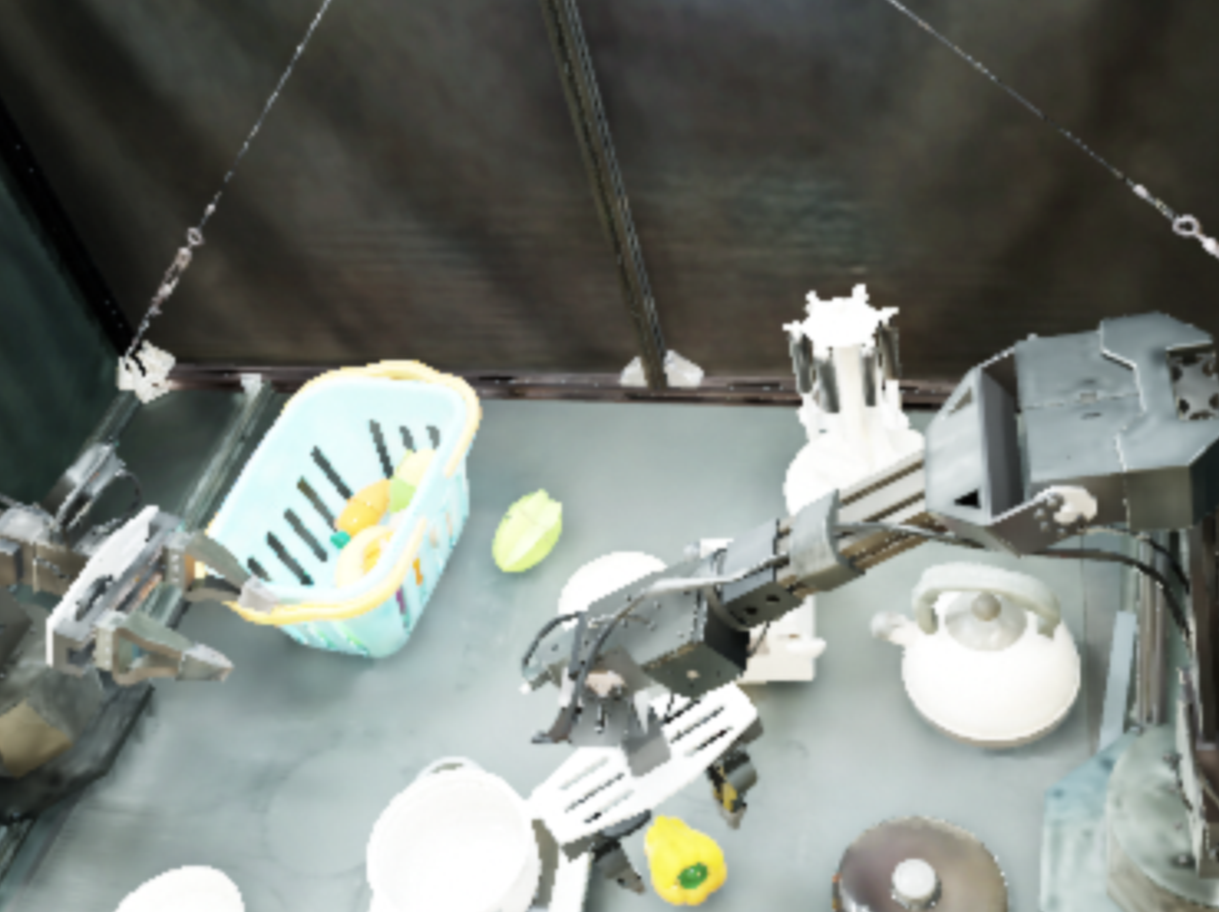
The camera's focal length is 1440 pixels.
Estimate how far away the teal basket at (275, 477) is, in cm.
125.7
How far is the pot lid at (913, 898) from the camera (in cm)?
92.2
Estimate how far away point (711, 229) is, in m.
1.23
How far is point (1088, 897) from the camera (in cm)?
91.4
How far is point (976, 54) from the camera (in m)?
1.04
